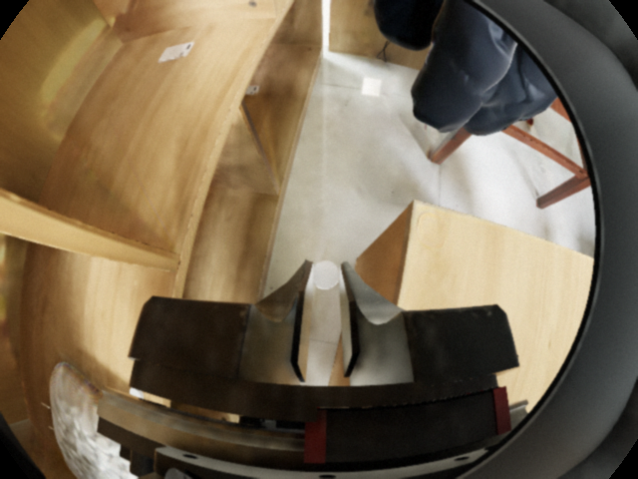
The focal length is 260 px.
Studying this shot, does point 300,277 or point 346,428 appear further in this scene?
point 300,277

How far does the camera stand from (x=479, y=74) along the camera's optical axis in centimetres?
24.7

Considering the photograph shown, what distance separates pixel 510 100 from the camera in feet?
1.006

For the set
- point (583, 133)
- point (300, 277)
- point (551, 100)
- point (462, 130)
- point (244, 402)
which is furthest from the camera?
point (462, 130)

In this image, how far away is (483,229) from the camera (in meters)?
0.206

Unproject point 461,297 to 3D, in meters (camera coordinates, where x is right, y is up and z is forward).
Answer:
(0.122, -0.050, 0.195)

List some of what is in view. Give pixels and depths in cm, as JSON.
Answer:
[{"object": "wooden chair", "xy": [579, 183], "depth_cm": 45.2}]

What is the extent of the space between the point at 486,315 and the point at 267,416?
36 millimetres

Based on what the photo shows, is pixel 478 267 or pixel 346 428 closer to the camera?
pixel 346 428

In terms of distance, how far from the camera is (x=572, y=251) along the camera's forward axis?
0.199m

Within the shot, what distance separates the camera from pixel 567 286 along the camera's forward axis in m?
0.192

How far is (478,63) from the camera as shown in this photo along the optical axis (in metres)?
0.230

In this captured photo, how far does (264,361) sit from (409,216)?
0.198 metres

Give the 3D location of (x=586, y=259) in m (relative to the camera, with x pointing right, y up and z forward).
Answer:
(0.330, -0.025, 0.196)

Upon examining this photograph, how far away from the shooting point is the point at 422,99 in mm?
357

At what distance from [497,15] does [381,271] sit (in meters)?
0.298

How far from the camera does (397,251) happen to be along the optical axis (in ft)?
0.782
